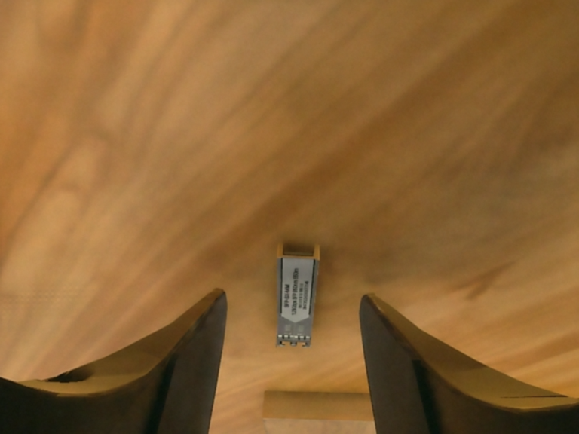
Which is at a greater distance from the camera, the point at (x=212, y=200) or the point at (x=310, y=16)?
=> The point at (x=212, y=200)
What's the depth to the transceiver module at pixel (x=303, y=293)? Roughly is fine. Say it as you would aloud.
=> Fifteen centimetres
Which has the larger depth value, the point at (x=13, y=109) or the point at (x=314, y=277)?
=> The point at (x=314, y=277)
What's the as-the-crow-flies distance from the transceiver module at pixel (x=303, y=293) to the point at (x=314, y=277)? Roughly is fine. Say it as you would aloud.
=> One centimetre
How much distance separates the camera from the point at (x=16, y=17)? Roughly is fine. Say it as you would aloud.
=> Nine centimetres
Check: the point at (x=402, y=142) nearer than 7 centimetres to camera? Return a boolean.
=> False
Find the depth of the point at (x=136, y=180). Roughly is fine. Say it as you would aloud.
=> Twelve centimetres
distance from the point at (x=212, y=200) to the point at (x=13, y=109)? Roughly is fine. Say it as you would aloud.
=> Six centimetres
